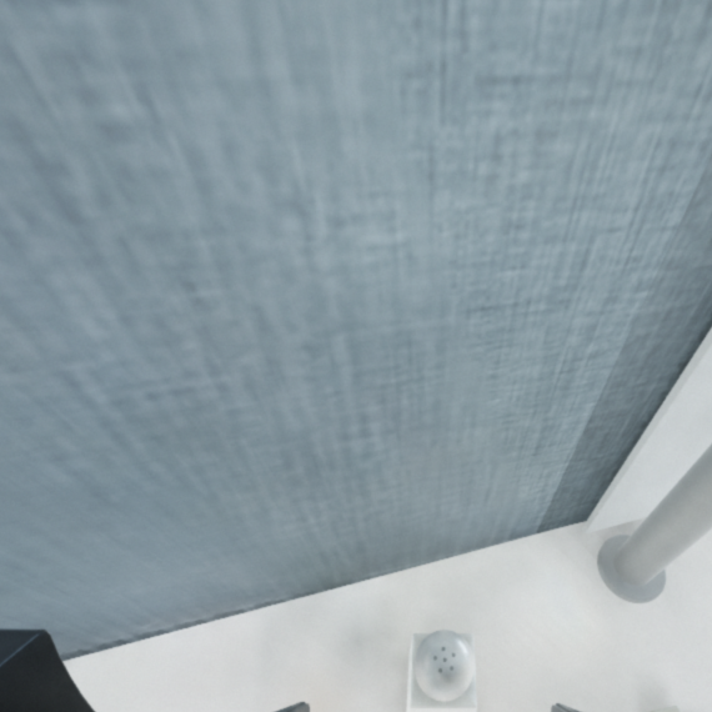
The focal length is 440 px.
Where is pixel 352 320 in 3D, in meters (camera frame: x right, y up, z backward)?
(0.003, 0.009, -0.121)

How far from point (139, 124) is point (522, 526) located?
253 mm

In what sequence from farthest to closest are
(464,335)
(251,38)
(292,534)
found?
(292,534) > (464,335) > (251,38)

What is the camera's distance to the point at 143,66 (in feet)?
0.270

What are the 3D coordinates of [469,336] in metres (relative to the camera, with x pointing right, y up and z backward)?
(0.038, 0.005, -0.129)

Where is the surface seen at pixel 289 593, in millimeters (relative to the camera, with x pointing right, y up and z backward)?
(-32, -141, -259)

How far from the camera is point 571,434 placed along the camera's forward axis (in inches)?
6.87

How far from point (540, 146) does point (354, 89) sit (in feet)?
0.133

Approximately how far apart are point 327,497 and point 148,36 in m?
0.154

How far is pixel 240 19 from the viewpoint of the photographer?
0.255 ft

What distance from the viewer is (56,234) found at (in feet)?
0.333

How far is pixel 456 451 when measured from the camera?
173 millimetres

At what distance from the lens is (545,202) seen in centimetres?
10.0

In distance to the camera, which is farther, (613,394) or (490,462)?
(490,462)

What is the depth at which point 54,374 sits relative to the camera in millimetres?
126

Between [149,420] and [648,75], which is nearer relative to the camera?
[648,75]

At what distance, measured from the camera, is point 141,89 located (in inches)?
3.33

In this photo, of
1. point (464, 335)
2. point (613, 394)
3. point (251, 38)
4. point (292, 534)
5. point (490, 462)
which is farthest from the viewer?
point (292, 534)

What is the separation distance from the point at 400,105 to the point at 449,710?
0.689ft

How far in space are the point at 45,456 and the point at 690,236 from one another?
19.7cm

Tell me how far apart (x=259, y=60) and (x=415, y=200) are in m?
0.037

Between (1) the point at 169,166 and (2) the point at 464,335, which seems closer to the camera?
(1) the point at 169,166

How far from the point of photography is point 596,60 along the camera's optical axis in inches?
3.16
